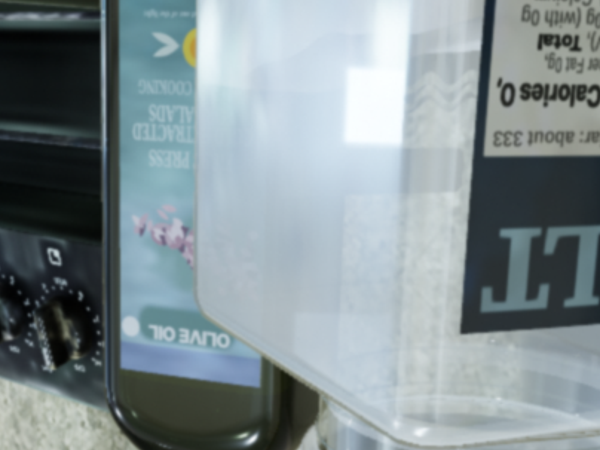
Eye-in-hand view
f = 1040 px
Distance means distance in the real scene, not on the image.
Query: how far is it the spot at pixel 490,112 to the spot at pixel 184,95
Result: 24.0 cm.
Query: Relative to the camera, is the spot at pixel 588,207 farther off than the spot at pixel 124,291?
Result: No.
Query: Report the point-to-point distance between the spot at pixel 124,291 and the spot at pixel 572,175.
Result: 26.1 cm.
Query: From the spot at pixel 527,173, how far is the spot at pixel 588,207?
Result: 0.9 cm.
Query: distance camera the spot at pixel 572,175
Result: 11.3 cm.
